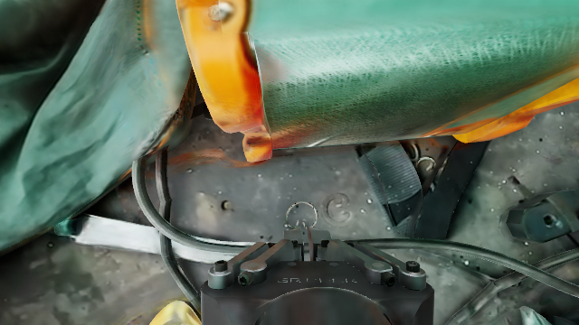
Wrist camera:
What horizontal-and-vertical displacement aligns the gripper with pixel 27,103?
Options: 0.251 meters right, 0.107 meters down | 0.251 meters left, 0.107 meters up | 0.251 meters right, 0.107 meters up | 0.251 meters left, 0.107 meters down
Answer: 0.251 meters left, 0.107 meters up
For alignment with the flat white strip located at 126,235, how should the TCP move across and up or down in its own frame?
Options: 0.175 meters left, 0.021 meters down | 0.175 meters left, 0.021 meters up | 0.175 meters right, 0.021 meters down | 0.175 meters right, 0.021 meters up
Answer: 0.175 meters left, 0.021 meters down
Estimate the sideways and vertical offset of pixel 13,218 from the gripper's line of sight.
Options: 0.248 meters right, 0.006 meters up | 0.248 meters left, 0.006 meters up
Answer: 0.248 meters left, 0.006 meters up
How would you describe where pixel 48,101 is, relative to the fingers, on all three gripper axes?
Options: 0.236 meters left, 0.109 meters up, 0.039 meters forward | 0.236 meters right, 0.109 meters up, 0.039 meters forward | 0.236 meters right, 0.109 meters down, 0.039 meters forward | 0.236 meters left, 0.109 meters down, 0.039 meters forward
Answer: 0.236 meters left, 0.109 meters up, 0.039 meters forward
